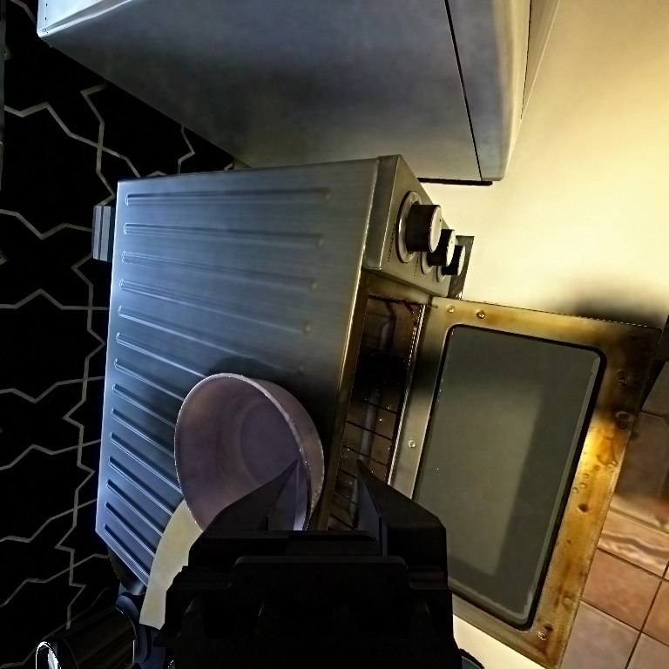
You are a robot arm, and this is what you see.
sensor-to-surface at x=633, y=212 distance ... 31 cm.
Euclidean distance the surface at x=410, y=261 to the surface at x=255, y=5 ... 19 cm.
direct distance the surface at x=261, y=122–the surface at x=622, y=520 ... 152 cm.
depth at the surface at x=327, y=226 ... 20 cm.
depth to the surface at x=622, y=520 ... 103 cm.
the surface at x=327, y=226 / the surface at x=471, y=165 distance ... 23 cm.
